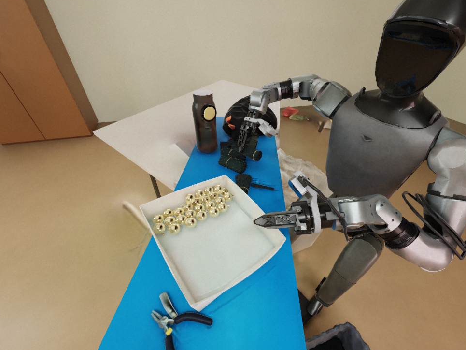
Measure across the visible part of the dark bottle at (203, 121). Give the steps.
Real size ≈ 25.8 cm
Opposite edges: (203, 90), (205, 154)
Apparent size = √((205 − 203)² + (154 − 90)²) = 64 px
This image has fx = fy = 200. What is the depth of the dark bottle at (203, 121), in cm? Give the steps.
Distance = focal length × real size / apparent size = 200 × 25.8 / 64 = 80.6 cm
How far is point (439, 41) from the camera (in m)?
0.274
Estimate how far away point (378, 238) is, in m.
0.645
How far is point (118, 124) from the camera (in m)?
1.126
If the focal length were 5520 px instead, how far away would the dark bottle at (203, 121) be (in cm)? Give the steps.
Distance = focal length × real size / apparent size = 5520 × 25.8 / 64 = 2225.2 cm
